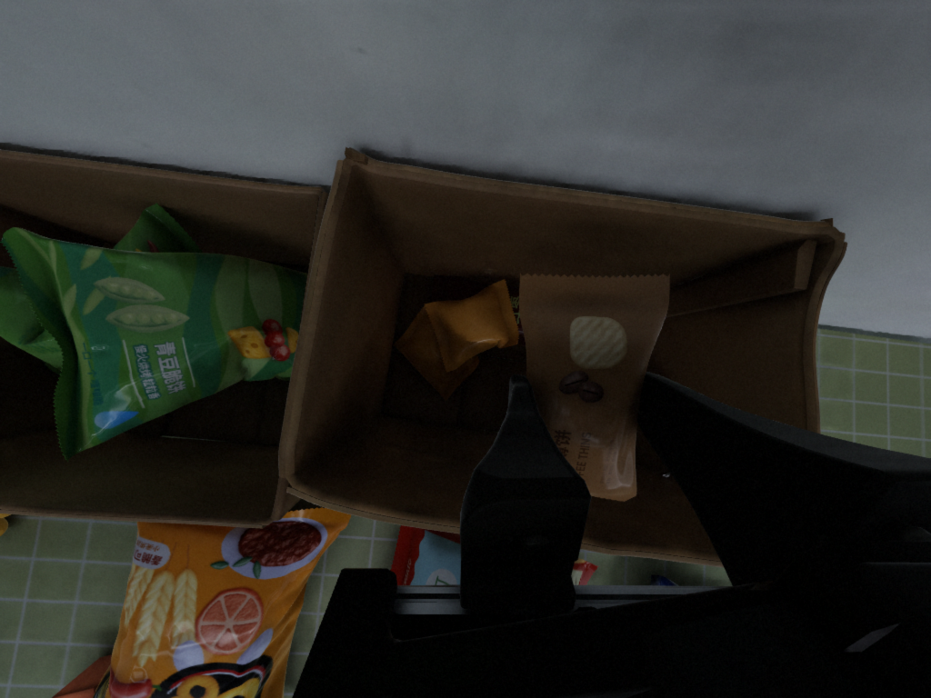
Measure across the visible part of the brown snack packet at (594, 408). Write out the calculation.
True span ≈ 9.1 cm
Opposite edges: (594, 277), (594, 497)
Span in the image = 497 − 277 = 220 px
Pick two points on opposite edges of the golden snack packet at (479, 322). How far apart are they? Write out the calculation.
True span ≈ 7.3 cm
Opposite edges: (437, 337), (512, 312)
Span in the image = √((512 − 437)² + (337 − 312)²) = 79 px
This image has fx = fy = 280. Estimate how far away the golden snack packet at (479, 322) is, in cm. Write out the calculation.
Distance = focal length × true span / span in the image = 280 × 7.3 / 79 = 25.9 cm
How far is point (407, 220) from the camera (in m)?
0.19
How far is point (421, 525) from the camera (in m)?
0.13
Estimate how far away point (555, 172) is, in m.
0.15
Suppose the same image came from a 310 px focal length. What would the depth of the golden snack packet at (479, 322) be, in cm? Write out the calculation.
Distance = focal length × true span / span in the image = 310 × 7.3 / 79 = 28.6 cm
